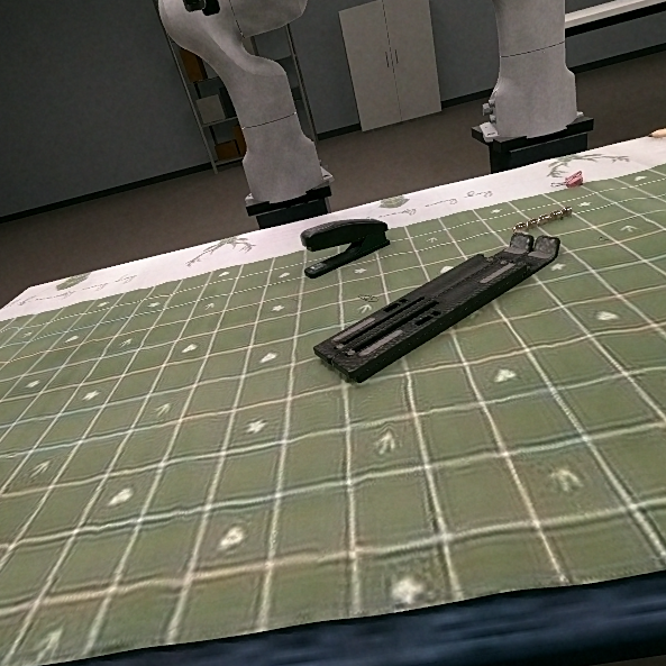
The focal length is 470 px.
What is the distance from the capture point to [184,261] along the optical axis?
0.79m

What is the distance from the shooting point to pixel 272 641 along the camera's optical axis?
23.5 cm

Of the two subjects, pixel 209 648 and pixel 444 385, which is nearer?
pixel 209 648

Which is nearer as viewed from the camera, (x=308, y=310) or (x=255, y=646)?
(x=255, y=646)

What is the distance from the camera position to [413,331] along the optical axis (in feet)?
1.32

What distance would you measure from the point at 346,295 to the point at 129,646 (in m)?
0.37

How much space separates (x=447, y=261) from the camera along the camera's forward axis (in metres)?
0.54

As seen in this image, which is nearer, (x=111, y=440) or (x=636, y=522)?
(x=636, y=522)

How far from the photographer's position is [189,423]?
1.304ft

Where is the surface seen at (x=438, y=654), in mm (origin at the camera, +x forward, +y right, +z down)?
(213, 47, 144)

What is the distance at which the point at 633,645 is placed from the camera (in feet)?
0.67

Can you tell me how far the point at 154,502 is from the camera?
0.33 m

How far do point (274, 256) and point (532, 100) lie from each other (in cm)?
56.3

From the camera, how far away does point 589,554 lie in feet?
0.75

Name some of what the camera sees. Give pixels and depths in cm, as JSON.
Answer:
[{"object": "black stapler", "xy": [315, 238], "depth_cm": 57.2}, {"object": "black folding stand", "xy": [357, 361], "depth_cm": 38.6}]

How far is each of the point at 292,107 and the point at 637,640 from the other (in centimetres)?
90.0

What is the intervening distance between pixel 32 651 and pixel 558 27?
3.403ft

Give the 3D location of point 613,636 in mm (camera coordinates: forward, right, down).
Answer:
(203, 121, 131)
